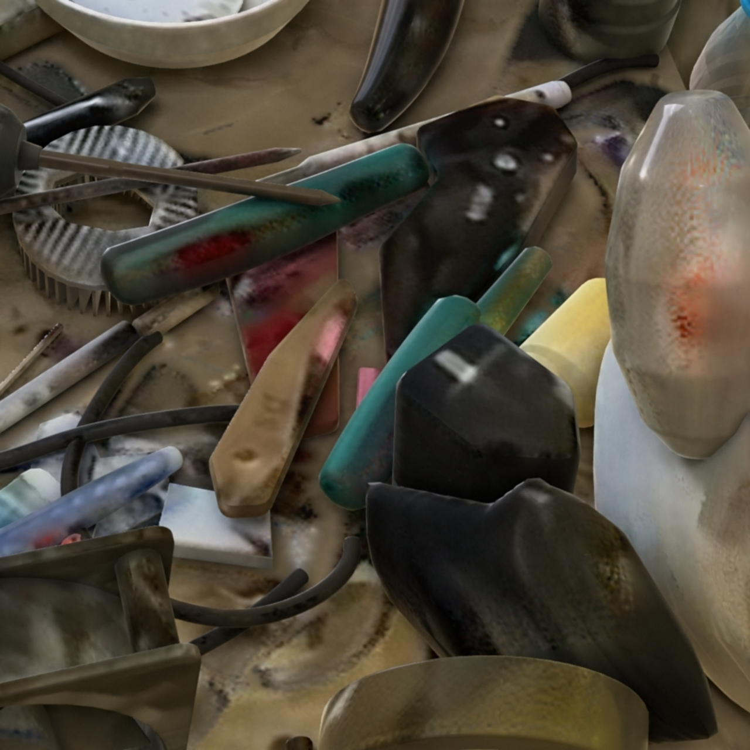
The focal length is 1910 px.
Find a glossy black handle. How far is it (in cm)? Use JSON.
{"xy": [425, 23], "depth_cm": 73.9}
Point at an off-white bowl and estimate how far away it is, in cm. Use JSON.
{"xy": [191, 43], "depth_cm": 71.1}
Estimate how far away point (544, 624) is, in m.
0.551
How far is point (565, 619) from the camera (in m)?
0.546
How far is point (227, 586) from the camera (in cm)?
61.9
